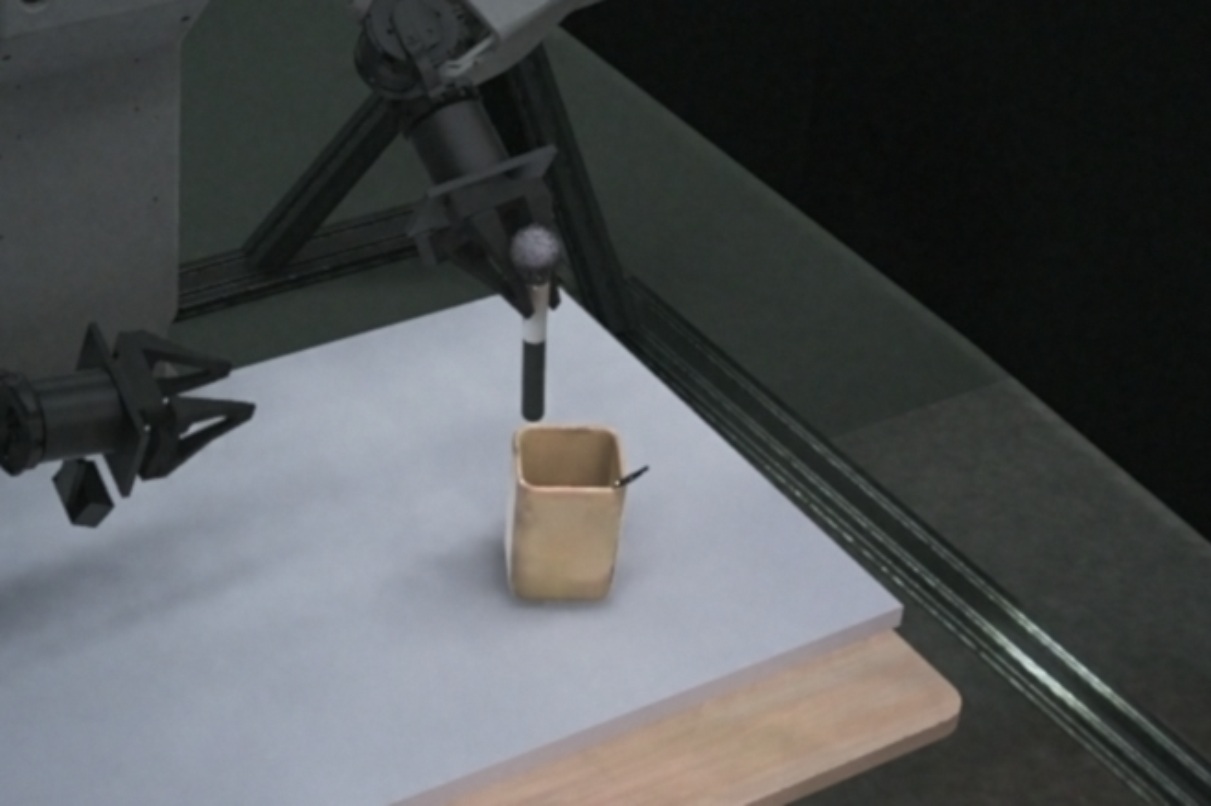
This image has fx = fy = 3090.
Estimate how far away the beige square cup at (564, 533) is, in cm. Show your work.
Real size ≈ 13.0 cm
Edge pixels: (561, 601), (570, 425)
Size in pixels = √((570 − 561)² + (601 − 425)²) = 176 px
Distance = focal length × real size / size in pixels = 3090 × 13.0 / 176 = 228.2 cm
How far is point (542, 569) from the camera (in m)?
2.255
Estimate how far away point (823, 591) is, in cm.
232.0
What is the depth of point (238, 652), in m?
2.203
